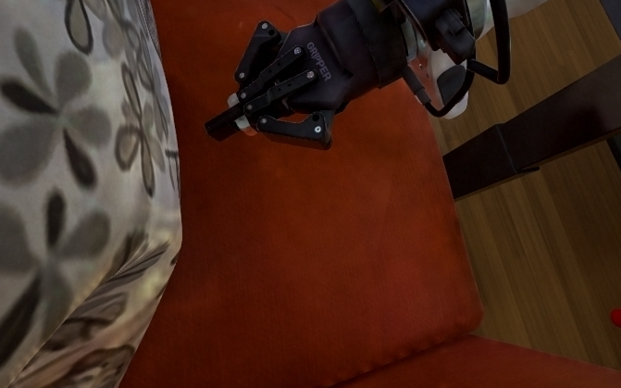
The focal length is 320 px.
Input: Given point (303, 35) and point (608, 103), return the one farther from the camera. Tell me briefly.
Output: I think point (608, 103).
Input: which one closer to camera, point (437, 130) or point (91, 103)? Tell me briefly.
Output: Point (91, 103) is in front.
Input: In terms of distance from the camera, does point (583, 288) exceed point (224, 93)? Answer yes or no.
Output: yes
Input: Estimate depth: point (69, 278). Tell me briefly.
Output: Roughly 10 cm.
Input: How far is point (69, 278) from point (303, 35)? Tell me briefly.
Output: ~24 cm
